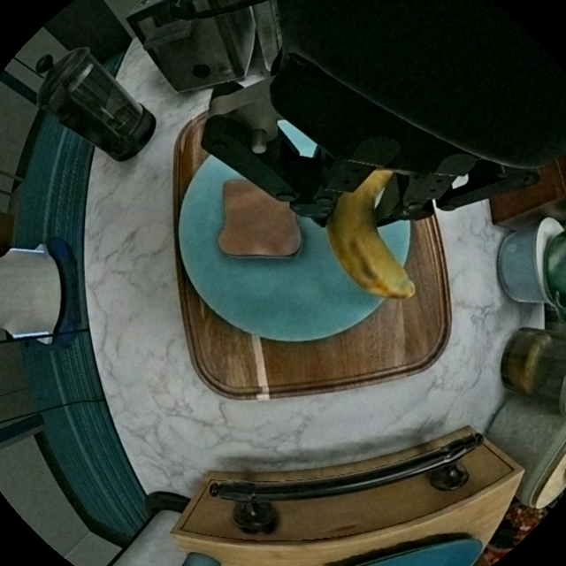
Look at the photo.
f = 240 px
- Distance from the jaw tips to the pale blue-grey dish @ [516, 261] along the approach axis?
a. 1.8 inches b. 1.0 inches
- a
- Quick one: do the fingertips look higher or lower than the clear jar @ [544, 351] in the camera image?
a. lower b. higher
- b
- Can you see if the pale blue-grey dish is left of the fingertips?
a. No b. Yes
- a
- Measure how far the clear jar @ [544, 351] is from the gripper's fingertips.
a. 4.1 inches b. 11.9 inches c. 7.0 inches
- b
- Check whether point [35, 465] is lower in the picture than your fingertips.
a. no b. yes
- b
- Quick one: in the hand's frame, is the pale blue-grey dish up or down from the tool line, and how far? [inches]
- 0.8 inches down
